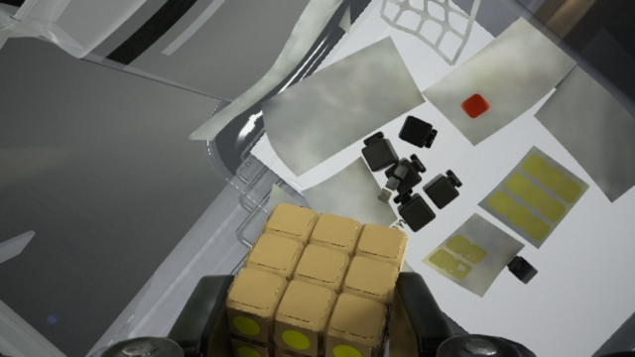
I need the approach-axis distance from the fingertips to the large grey sheet at x=328, y=108. Answer: 33.0 centimeters.
Operator check: the plain grey sheet at x=569, y=119 left or right of TCP? Answer: Right.
From the jaws, how far left or right is the large grey sheet at x=328, y=108? Answer: 1.0 centimeters right.
Determine the left-right offset of the sheet at x=480, y=98 from the fingertips. Answer: 12.3 centimeters right.
How far must the end effector move forward until its tips are level with the sheet at x=480, y=98? Answer: 31.8 centimeters.
